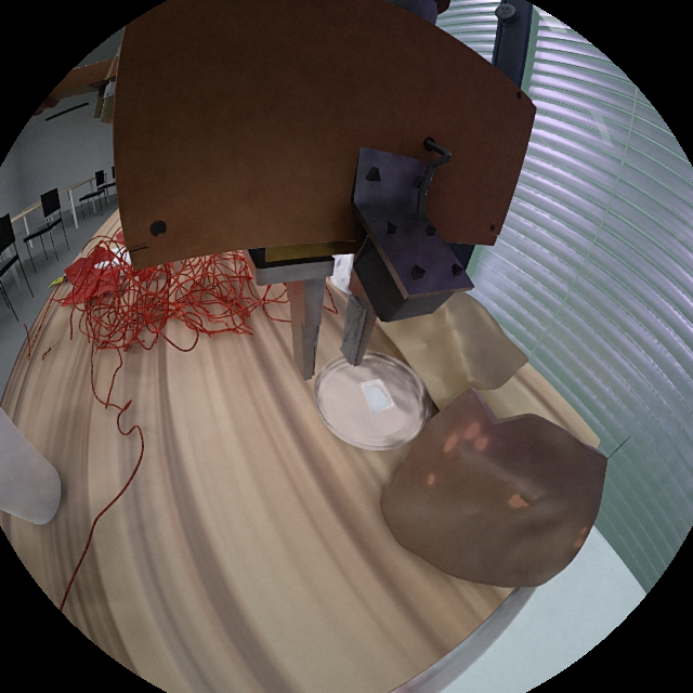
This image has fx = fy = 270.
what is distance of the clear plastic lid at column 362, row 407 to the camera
About 20.0 centimeters.
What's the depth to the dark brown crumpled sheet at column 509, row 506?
About 10.2 centimeters.
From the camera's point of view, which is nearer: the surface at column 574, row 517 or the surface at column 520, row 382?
The surface at column 574, row 517.
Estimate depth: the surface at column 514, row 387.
About 24.2 centimeters.
